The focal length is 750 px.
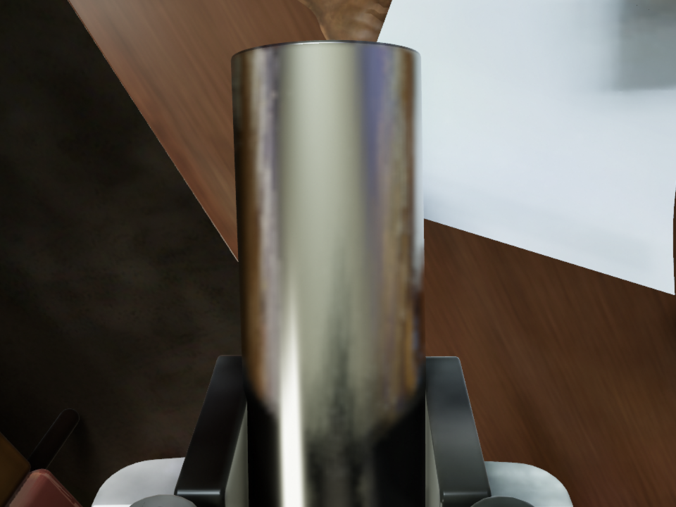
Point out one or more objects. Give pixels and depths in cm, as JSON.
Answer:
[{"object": "metal cylinder", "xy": [301, 297], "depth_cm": 11.3}]

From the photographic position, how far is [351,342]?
0.113 m

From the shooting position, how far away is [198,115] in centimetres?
25.6

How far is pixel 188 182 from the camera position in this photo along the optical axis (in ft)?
0.884

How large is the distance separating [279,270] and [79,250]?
2.447 feet

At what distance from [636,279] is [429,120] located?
0.194ft

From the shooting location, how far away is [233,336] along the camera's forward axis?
2.731ft

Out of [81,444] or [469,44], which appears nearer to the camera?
[469,44]

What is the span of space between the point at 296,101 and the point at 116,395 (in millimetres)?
863

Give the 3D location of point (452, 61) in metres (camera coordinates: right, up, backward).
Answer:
(0.028, 0.047, -0.181)

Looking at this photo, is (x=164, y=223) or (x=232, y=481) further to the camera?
(x=164, y=223)

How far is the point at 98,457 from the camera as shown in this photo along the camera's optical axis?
97.2cm

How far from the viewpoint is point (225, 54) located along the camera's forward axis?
9.59 inches

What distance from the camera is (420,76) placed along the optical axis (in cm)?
12.2

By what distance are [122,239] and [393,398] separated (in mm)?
717

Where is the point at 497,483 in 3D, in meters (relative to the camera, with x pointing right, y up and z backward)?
(0.023, -0.033, -0.108)

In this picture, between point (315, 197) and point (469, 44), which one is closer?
point (315, 197)

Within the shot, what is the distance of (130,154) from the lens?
74.0 centimetres
